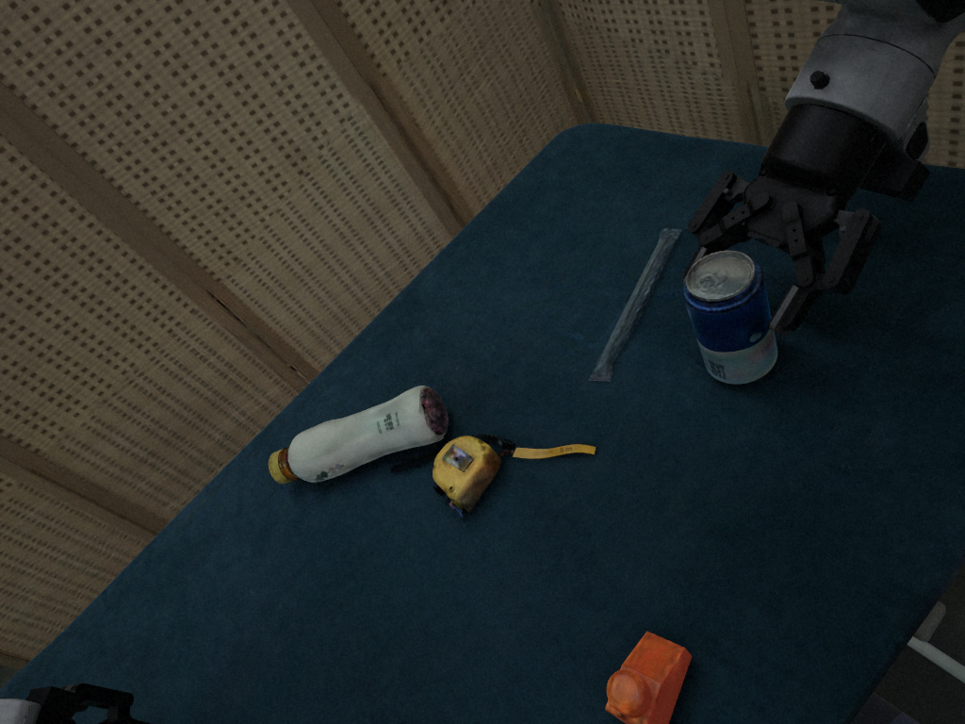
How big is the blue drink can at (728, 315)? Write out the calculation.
Real size ≈ 12.0 cm
Edges: (716, 251), (742, 383)
Apparent size = √((742 − 716)² + (383 − 251)²) = 135 px
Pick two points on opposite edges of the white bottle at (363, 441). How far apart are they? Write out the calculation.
Real size ≈ 5.5 cm
Edges: (354, 414), (370, 460)
Apparent size = √((370 − 354)² + (460 − 414)²) = 49 px
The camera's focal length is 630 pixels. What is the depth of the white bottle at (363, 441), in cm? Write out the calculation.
Depth = focal length × real size ÷ apparent size = 630 × 5.5 ÷ 49 = 70.7 cm
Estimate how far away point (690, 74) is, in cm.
116.8
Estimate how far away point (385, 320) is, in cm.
89.8
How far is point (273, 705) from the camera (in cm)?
59.2
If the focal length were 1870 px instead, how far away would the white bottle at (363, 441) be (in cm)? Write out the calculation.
Depth = focal length × real size ÷ apparent size = 1870 × 5.5 ÷ 49 = 209.9 cm
